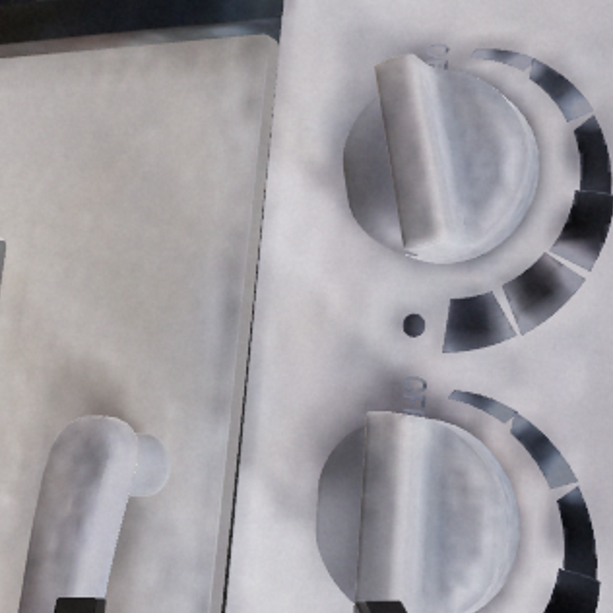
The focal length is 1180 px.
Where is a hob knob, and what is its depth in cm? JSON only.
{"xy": [406, 150], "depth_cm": 22.5}
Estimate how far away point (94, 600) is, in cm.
16.2
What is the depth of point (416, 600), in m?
0.215
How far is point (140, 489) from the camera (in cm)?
26.6
